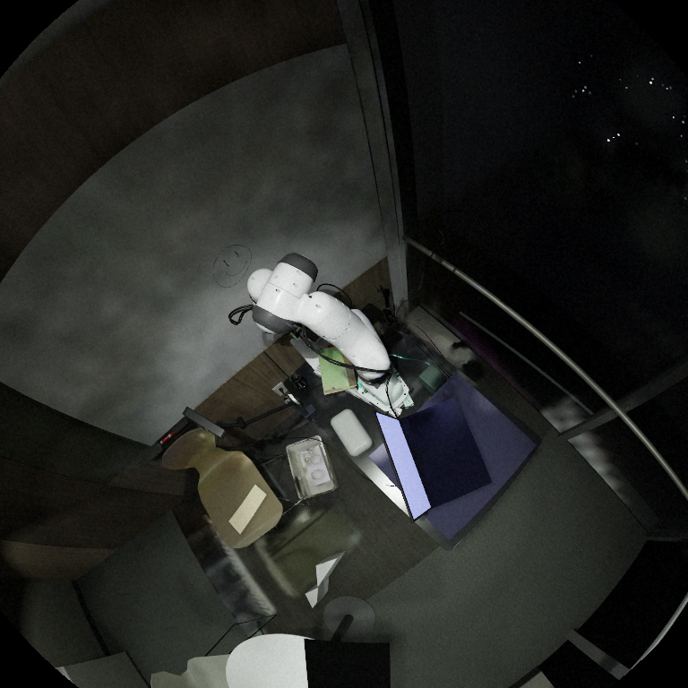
Q: Would the paper at column 240, row 519 be more than 6 feet from the camera in this shot?
A: no
Q: In terms of distance from the camera, by what margin does pixel column 296, row 417 exceed the laptop at column 436, row 442?
A: about 4.3 feet
Q: Find the distance between the chair at column 237, row 477 and the camera.
A: about 4.6 feet
Q: Please give distance of the laptop at column 436, row 442 from the paper at column 240, row 519.
A: about 3.5 feet
Q: Which is nearer in depth, pixel column 411, row 227 or pixel column 99, row 158?
A: pixel column 99, row 158
